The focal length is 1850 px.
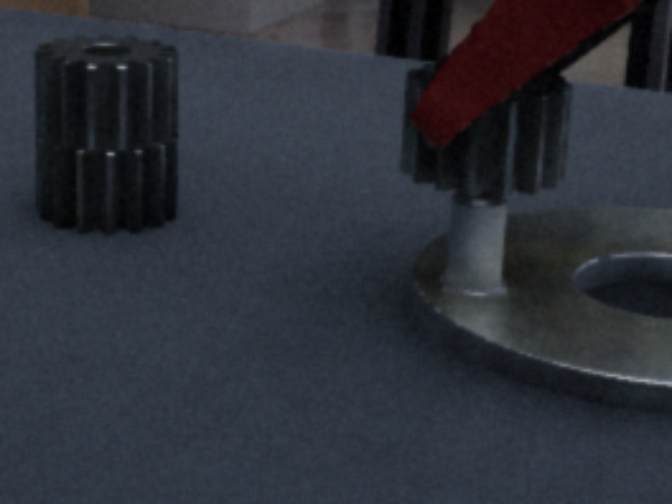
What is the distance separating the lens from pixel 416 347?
46.7 cm

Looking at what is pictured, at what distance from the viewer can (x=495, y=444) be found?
1.361ft

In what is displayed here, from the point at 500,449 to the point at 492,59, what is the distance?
93mm

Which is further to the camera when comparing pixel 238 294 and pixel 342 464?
pixel 238 294

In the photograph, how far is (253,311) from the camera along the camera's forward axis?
486 millimetres

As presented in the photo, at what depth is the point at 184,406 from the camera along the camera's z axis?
427mm

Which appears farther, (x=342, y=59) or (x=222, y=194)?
(x=342, y=59)

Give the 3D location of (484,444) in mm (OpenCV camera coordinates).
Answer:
(33, 43, 415)

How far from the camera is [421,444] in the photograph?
1.355ft

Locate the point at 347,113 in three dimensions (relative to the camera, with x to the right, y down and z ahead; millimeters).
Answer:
(4, -51, 683)

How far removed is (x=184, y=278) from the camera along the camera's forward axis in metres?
0.51

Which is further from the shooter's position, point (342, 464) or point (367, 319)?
point (367, 319)

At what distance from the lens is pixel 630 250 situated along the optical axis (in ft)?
1.71

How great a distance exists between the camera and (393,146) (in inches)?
25.31

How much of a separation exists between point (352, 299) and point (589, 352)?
7.7 centimetres

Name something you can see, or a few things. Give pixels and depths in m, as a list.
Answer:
- gear (110, 95): 0.530 m

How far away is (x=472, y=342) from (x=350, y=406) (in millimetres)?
43

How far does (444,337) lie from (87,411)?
97mm
